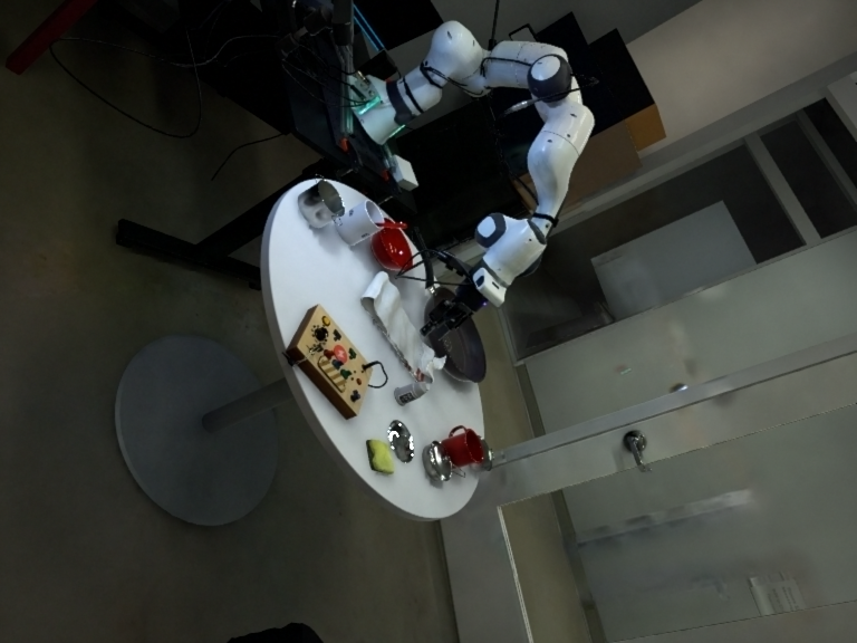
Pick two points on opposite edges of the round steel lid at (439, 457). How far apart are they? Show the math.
Physical size ~ 9.8 cm
Opposite edges: (434, 441), (447, 481)
Size in the image = sqrt((447 - 434)**2 + (481 - 441)**2) = 42 px
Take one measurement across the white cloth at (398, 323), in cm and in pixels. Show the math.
Physical size ~ 28.3 cm
Opposite edges: (370, 283), (432, 371)
Size in the image = sqrt((432 - 370)**2 + (371 - 283)**2) = 108 px
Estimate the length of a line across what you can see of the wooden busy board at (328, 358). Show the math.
Physical size ~ 19.7 cm
Opposite edges: (297, 328), (364, 392)
Size in the image = sqrt((364 - 297)**2 + (392 - 328)**2) = 93 px
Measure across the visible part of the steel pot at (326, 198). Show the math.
Physical size ~ 9.4 cm
Opposite edges: (304, 190), (336, 217)
Size in the image = sqrt((336 - 304)**2 + (217 - 190)**2) = 42 px
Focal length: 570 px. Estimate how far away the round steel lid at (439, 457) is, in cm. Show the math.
Depth = focal length * physical size / size in the image = 570 * 9.8 / 42 = 133.0 cm
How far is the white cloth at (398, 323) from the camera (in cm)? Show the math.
Depth = focal length * physical size / size in the image = 570 * 28.3 / 108 = 149.4 cm
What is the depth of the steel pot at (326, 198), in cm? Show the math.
Depth = focal length * physical size / size in the image = 570 * 9.4 / 42 = 127.6 cm
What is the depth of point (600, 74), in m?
2.50
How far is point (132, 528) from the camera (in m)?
1.46
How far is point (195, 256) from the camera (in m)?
1.92
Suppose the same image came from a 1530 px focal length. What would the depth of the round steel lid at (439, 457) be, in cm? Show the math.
Depth = focal length * physical size / size in the image = 1530 * 9.8 / 42 = 357.0 cm
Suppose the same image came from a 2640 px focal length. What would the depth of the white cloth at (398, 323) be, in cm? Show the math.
Depth = focal length * physical size / size in the image = 2640 * 28.3 / 108 = 691.8 cm
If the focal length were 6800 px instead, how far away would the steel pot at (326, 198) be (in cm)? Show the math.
Depth = focal length * physical size / size in the image = 6800 * 9.4 / 42 = 1521.9 cm
